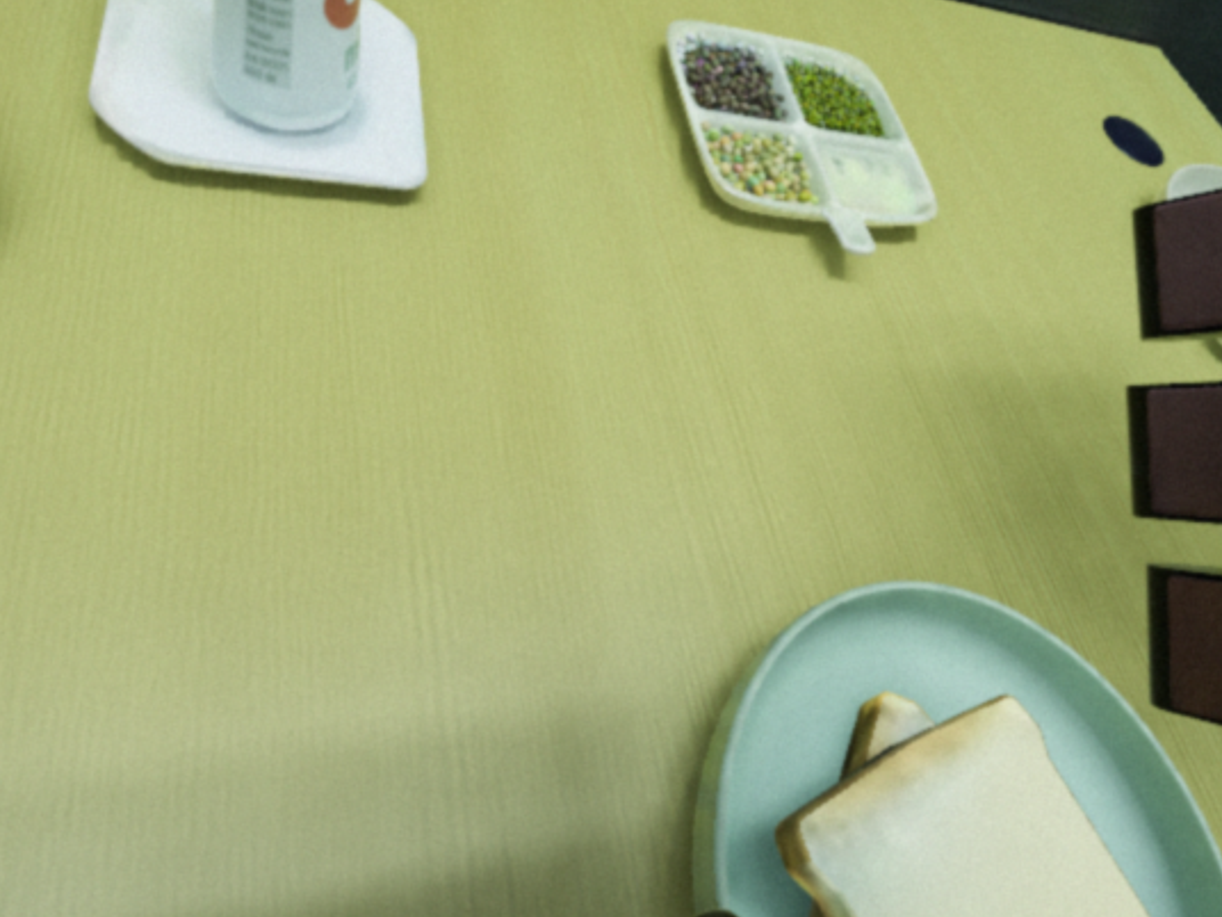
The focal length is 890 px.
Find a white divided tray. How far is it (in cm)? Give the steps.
Position in the image: (774, 46)
Edges: (677, 83), (932, 187)
Size in pixels = √((932 - 677)² + (187 - 83)²) = 275 px
Real size ≈ 17.3 cm
Depth = focal length × real size / size in pixels = 890 × 17.3 / 275 = 56.0 cm
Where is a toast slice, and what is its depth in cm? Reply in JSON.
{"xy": [949, 867], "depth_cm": 28.2}
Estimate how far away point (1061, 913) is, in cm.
28.5
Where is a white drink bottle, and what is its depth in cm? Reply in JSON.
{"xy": [263, 37], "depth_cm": 37.6}
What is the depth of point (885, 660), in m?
0.37
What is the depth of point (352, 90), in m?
0.42
